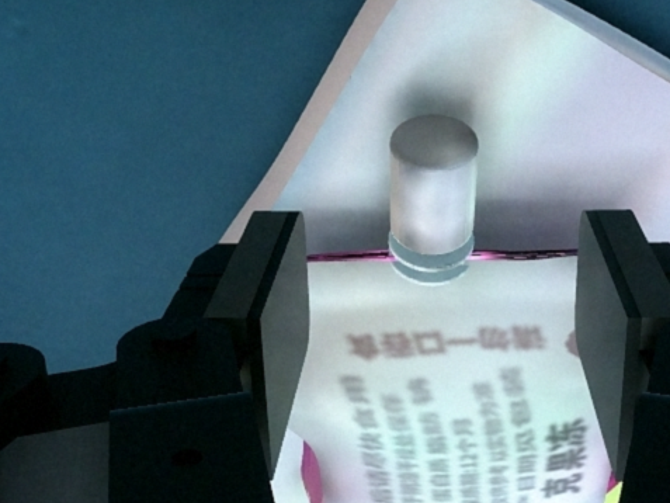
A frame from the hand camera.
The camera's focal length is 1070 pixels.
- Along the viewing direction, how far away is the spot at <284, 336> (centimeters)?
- 13.8 cm
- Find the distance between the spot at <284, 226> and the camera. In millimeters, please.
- 146 mm
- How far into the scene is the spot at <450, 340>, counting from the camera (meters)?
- 0.222 m
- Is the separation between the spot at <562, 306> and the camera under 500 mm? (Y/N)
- Y
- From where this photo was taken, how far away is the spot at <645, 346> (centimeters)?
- 11.8 cm
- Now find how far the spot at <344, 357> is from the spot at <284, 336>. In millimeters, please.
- 90 mm
